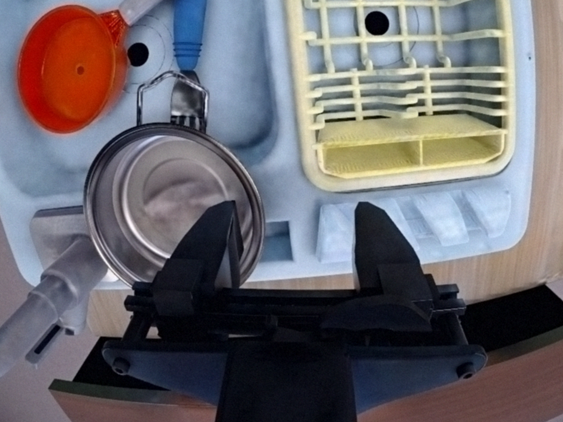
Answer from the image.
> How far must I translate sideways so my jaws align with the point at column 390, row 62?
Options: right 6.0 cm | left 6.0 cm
right 6.0 cm
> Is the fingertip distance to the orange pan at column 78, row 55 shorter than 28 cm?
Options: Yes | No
Yes
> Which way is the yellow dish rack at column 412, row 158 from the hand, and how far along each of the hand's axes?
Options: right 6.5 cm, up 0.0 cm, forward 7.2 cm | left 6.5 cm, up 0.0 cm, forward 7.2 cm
right 6.5 cm, up 0.0 cm, forward 7.2 cm
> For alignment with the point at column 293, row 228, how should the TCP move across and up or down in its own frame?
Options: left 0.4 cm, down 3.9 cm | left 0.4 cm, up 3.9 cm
left 0.4 cm, down 3.9 cm
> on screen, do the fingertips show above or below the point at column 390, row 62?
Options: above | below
below
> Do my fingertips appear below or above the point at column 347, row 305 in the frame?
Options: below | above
above
